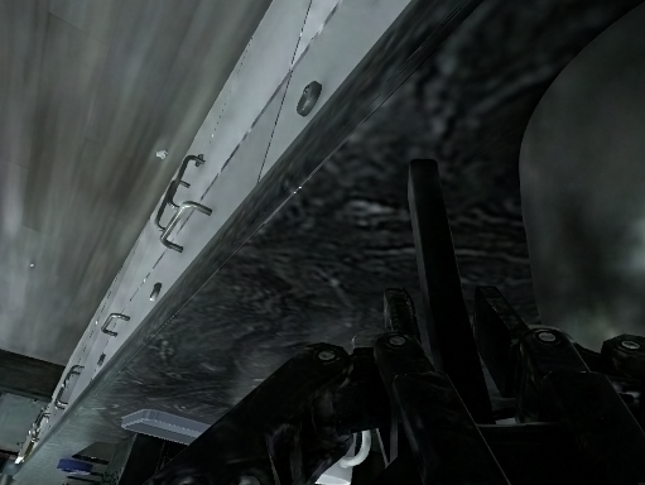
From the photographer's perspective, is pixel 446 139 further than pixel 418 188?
Yes

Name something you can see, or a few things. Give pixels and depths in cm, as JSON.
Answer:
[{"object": "plastic lid", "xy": [172, 430], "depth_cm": 89.0}, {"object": "base door", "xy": [275, 67], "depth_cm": 53.9}]

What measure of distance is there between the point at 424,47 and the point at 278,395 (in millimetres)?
142

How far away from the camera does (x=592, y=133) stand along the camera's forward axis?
0.481 feet

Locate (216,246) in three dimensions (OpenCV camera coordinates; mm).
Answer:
(-78, 3, 359)

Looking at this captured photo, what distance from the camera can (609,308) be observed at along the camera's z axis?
132mm

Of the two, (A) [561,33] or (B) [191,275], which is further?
(B) [191,275]

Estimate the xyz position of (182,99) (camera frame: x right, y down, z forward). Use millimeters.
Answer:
(-398, -409, 1396)

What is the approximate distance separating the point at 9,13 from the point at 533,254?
150.2 centimetres

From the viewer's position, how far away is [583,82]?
0.517 ft

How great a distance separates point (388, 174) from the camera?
0.784 feet

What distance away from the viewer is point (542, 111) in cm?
18.0

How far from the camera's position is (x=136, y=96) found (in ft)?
4.653

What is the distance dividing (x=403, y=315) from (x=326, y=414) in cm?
4.0

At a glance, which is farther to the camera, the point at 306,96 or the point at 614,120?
the point at 306,96

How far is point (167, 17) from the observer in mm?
1187

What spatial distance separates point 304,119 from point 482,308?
214mm

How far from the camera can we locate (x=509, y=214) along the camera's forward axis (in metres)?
0.248
